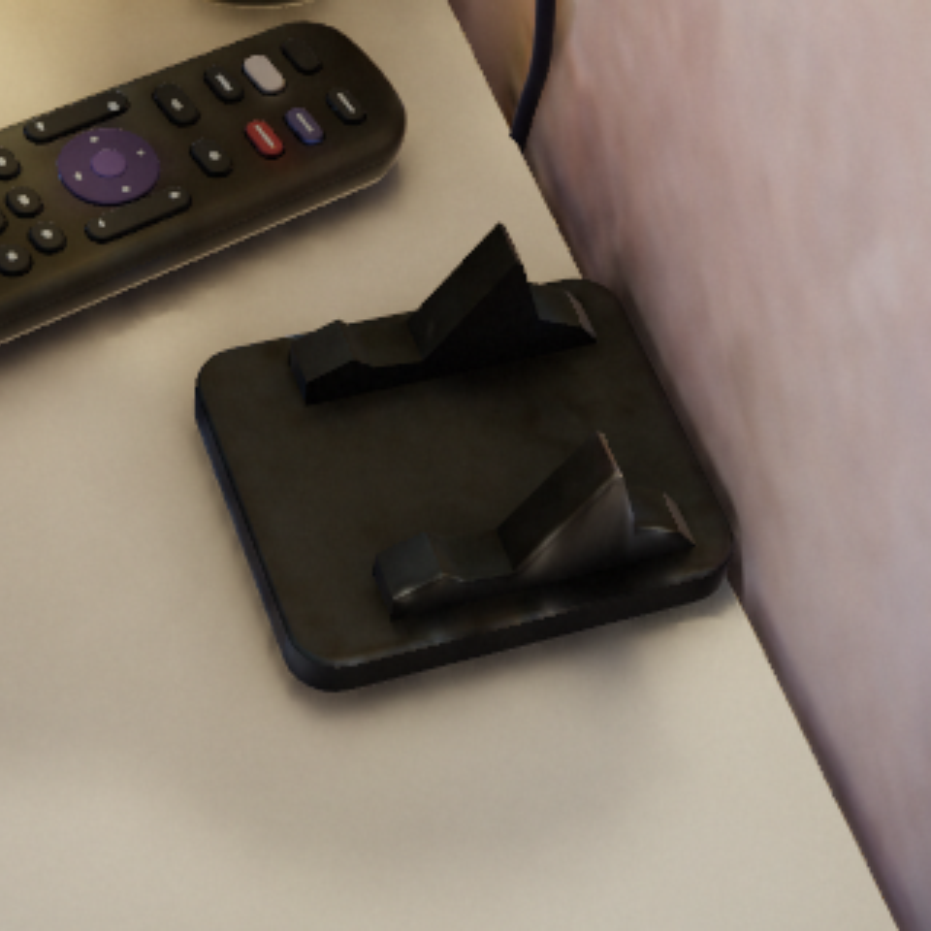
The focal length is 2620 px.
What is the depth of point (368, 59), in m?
0.673
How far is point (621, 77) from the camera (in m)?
0.623
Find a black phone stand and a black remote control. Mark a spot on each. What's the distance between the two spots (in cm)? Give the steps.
Black phone stand: pixel (498, 440), depth ≈ 61.8 cm
Black remote control: pixel (170, 155), depth ≈ 64.3 cm
Difference in the image plane ≈ 10.8 cm
Depth difference = 64.3 − 61.8 = 2.5 cm
Straight-line distance = √(difference in the image plane² + depth difference²) = √(10.8² + 2.5²) = 11.1 cm
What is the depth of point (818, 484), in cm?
56.5
